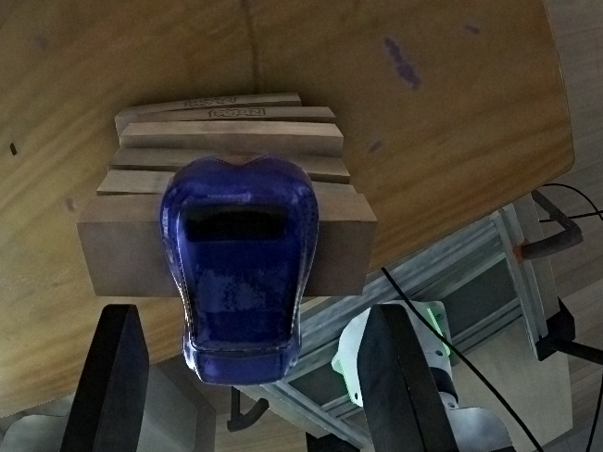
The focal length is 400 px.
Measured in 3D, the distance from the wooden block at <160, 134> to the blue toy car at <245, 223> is 7.0cm.
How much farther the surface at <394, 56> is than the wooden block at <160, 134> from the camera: 3.9cm.
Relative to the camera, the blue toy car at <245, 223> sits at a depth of 7.1cm.
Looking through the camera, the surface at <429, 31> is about 15.8cm away.
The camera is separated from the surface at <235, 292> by 7.8cm.
